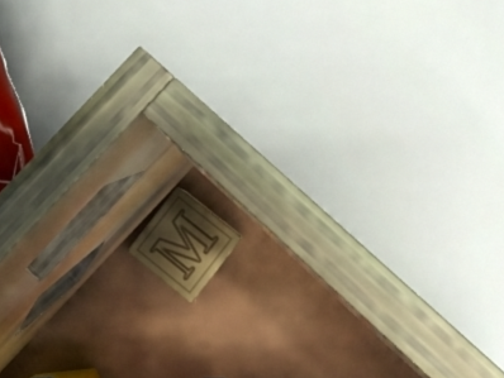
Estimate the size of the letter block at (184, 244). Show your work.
Real size ≈ 2.8 cm
Edge pixels: (159, 276), (211, 211)
Apparent size = sqrt((211 - 159)^2 + (276 - 211)^2) = 83 px
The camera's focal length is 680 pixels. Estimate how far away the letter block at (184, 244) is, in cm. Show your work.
Depth = focal length * real size / apparent size = 680 * 2.8 / 83 = 22.9 cm
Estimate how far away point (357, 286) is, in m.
0.124
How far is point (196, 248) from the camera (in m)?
0.234
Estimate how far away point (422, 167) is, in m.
0.263
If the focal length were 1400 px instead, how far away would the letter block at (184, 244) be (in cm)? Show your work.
Depth = focal length * real size / apparent size = 1400 * 2.8 / 83 = 47.2 cm
